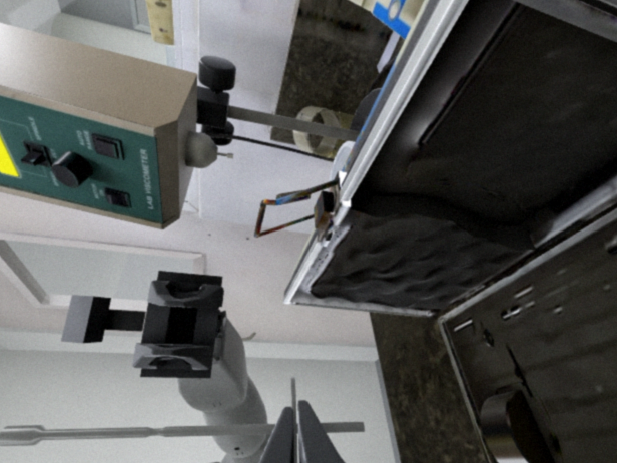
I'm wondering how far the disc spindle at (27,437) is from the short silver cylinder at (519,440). Around 23.2 cm.
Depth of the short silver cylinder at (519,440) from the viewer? Around 16.8 cm.
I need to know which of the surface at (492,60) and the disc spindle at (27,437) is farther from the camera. The surface at (492,60).
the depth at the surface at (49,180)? Around 24.1 cm.
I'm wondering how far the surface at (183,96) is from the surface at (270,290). Around 106.3 cm.
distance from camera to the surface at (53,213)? Around 81.9 cm.
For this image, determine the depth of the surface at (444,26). Around 8.8 cm.
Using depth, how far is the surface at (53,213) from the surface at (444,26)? Around 107.1 cm.
